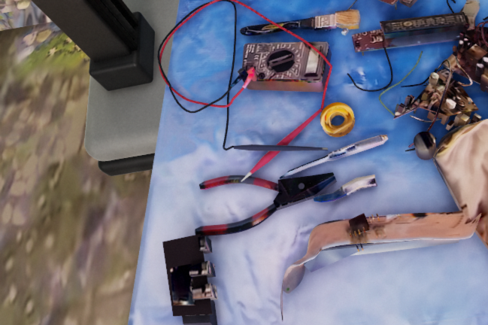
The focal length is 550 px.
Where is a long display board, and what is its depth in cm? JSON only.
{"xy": [394, 31], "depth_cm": 71.8}
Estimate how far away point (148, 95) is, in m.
1.33
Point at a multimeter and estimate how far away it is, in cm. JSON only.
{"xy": [305, 62], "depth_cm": 72.9}
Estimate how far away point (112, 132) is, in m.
1.32
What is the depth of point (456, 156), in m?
0.63
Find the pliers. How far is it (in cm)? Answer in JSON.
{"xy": [310, 189], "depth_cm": 67.9}
